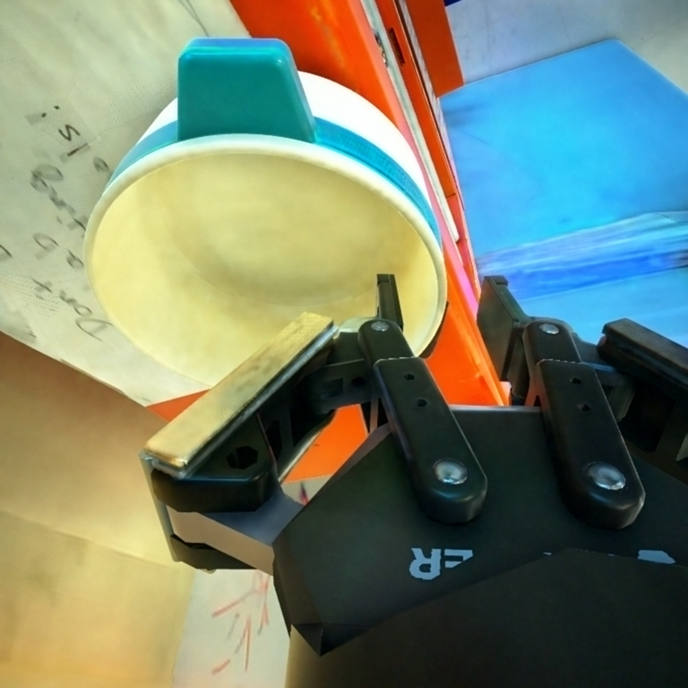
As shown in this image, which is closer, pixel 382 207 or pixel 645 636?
pixel 645 636

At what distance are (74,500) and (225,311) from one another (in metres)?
0.240

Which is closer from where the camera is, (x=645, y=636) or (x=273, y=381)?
(x=645, y=636)

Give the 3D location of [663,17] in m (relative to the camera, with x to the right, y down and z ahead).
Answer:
(0.679, -0.694, 0.962)

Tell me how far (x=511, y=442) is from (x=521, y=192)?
751 mm

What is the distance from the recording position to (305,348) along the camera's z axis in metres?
0.110

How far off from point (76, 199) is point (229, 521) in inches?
7.12

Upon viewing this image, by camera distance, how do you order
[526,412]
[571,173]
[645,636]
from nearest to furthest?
[645,636] → [526,412] → [571,173]

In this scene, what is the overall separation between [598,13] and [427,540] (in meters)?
1.266

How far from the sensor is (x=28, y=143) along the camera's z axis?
0.180 metres

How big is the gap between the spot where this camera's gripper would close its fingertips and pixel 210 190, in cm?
10.4

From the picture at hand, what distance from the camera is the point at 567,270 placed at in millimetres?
583

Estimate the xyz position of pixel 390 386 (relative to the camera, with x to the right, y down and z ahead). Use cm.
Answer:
(1.0, 0.9, 9.5)

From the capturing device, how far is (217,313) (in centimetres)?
22.2

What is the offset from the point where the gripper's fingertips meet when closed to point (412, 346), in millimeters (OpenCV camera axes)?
(-7, 18, 14)

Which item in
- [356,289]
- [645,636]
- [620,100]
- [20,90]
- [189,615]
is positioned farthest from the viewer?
[620,100]

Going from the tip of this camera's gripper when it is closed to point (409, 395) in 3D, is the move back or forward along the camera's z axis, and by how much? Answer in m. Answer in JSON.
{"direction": "back", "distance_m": 0.078}

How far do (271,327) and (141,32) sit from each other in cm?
12.9

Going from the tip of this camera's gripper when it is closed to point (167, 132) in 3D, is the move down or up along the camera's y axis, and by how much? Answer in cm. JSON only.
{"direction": "up", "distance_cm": 4.2}

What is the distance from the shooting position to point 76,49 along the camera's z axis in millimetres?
153

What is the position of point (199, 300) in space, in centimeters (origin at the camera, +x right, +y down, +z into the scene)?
(-6.9, -2.1, 21.7)

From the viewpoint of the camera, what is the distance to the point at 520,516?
0.247 feet

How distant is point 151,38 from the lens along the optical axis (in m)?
0.150

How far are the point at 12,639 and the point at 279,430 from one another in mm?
320

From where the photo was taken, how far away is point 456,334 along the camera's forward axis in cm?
26.9

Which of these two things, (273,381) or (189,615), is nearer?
(273,381)

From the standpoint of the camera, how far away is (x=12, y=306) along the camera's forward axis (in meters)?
0.252
